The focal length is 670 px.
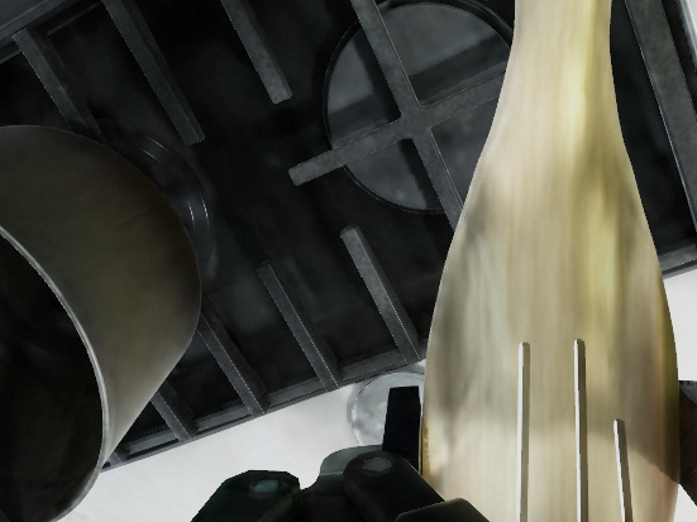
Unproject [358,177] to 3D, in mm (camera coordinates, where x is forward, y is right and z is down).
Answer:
(400, 8, -49)

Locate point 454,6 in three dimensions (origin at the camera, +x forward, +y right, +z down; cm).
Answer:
(36.1, 5.8, -13.5)

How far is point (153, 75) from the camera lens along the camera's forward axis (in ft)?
1.232

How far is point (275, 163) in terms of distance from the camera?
1.426 ft

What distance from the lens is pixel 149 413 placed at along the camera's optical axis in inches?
20.14

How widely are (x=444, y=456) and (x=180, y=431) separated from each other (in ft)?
1.190

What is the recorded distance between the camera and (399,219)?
42.9cm

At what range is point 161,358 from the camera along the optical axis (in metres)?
0.354

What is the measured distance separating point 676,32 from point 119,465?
47.5 cm

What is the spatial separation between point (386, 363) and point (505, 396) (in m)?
0.289

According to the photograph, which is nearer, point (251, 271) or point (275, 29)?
point (275, 29)

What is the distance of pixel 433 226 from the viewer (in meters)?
0.425

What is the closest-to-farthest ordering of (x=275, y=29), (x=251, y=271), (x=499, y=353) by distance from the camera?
1. (x=499, y=353)
2. (x=275, y=29)
3. (x=251, y=271)

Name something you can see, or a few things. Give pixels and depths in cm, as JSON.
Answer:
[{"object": "slotted turner", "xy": [548, 207], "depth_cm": 13.8}]

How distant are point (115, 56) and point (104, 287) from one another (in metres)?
0.188

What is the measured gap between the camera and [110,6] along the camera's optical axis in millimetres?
368

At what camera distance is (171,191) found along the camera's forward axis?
450 millimetres
